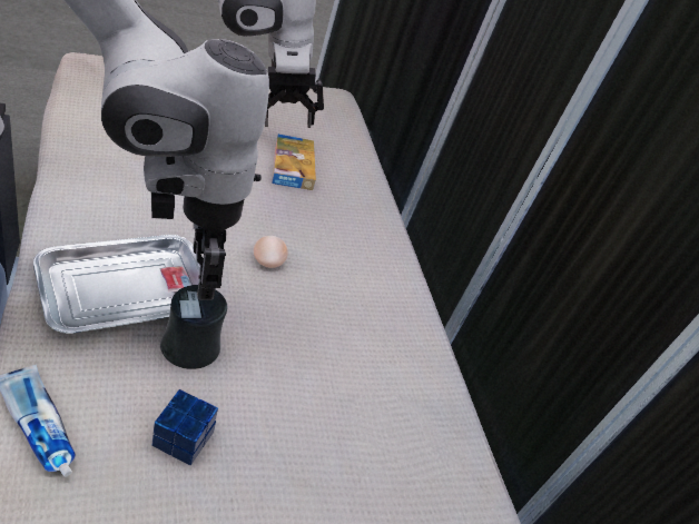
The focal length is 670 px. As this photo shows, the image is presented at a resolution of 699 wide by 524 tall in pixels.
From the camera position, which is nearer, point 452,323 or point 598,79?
point 598,79

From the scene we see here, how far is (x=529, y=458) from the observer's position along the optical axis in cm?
153.0

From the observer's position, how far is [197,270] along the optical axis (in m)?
1.122

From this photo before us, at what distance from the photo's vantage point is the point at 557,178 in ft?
4.641

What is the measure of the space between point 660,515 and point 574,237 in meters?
0.546

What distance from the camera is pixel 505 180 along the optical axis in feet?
5.268

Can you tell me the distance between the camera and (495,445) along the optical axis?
1.646 m

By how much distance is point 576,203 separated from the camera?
136.5 cm

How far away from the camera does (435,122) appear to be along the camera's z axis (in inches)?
77.90

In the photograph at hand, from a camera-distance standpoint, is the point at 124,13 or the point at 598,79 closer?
the point at 124,13

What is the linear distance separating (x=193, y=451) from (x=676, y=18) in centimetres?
104.3

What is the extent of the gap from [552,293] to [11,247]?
1.181 m

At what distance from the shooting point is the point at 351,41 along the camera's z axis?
6.416 feet

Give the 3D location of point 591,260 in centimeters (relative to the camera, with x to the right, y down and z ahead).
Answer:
(48.4, -0.2, 133.0)

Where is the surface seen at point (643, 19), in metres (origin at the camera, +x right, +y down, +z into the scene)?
(0.530, -0.437, 1.196)

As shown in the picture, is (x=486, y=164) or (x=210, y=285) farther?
(x=486, y=164)

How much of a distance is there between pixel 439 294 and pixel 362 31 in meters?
0.791
